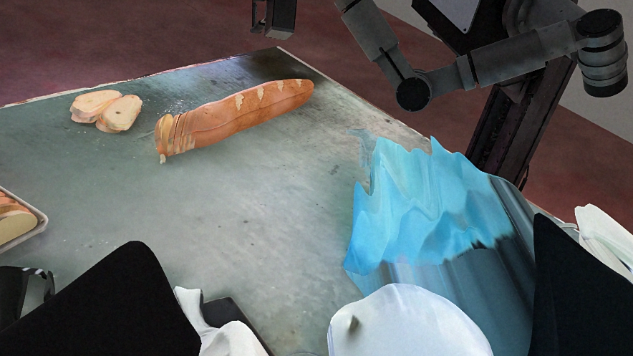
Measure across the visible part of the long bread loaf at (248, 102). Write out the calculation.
Real size ≈ 8.7 cm
Endpoints: (244, 90), (257, 124)
Size in pixels = √((257 - 244)² + (124 - 90)²) = 36 px
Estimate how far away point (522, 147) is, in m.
1.75
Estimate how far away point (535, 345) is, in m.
1.05
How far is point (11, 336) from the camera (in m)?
0.89
